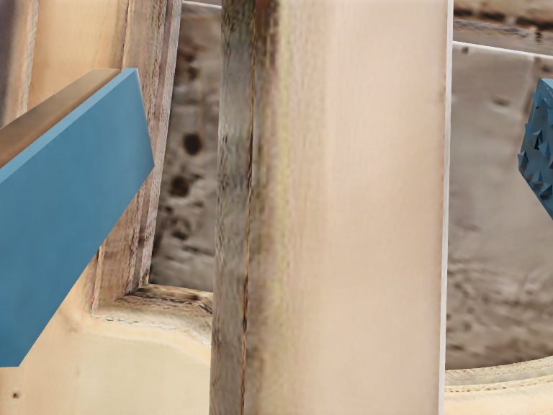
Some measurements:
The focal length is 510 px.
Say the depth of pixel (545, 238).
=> Around 18.8 cm
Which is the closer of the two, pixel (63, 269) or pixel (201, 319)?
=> Pixel (63, 269)
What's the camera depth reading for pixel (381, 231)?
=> Around 8.8 cm
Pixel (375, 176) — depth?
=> Around 8.8 cm
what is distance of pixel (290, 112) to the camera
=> Around 9.0 cm
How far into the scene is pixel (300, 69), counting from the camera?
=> Around 8.9 cm
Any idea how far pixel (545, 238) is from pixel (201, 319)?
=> Around 13.2 cm
